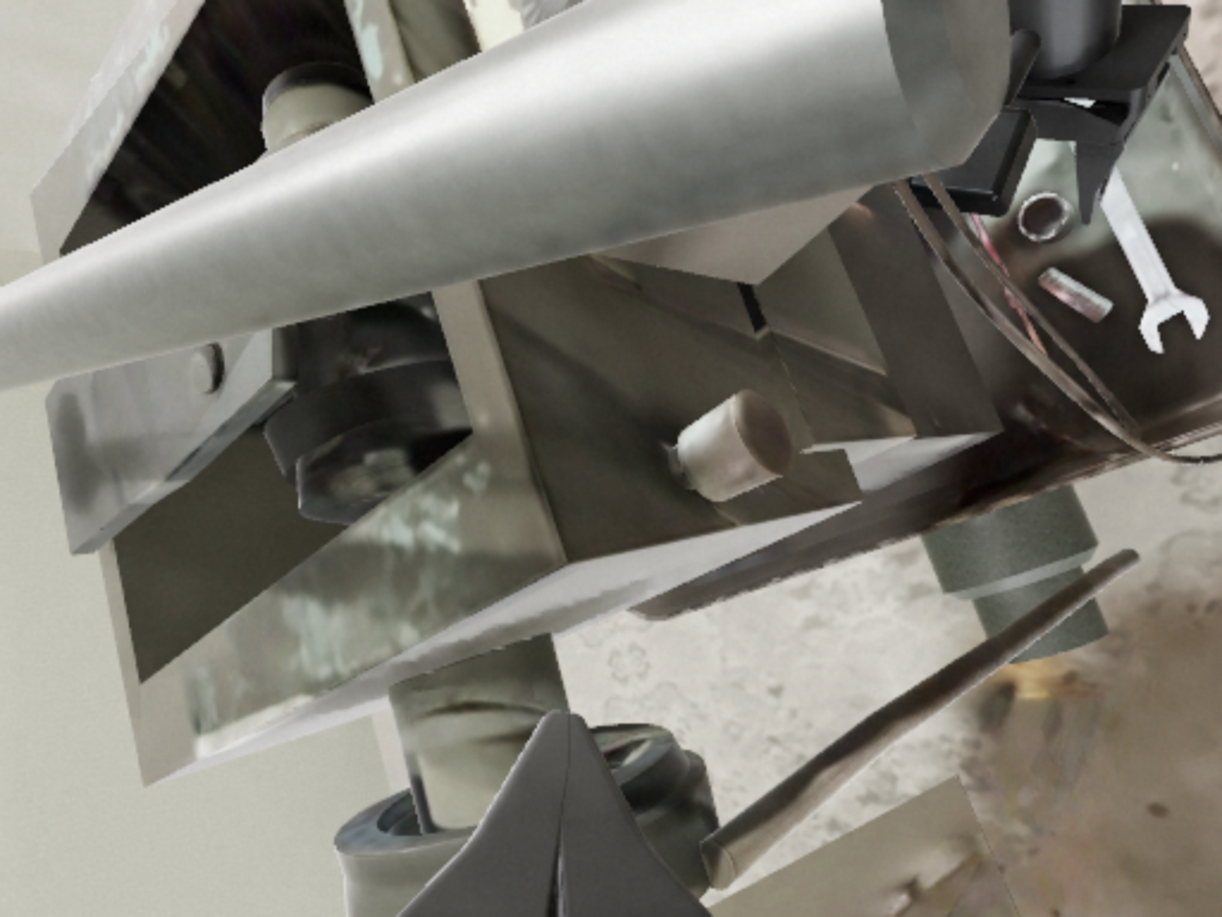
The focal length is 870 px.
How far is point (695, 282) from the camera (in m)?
0.301
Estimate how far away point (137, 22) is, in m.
0.330
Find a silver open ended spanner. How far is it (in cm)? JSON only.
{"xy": [1137, 237], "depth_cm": 48.9}
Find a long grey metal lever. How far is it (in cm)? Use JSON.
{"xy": [535, 177], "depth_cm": 5.5}
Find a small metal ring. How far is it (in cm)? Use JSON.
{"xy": [1039, 218], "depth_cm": 52.3}
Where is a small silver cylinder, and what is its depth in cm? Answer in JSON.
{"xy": [1082, 294], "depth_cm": 50.3}
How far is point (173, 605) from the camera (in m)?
0.383
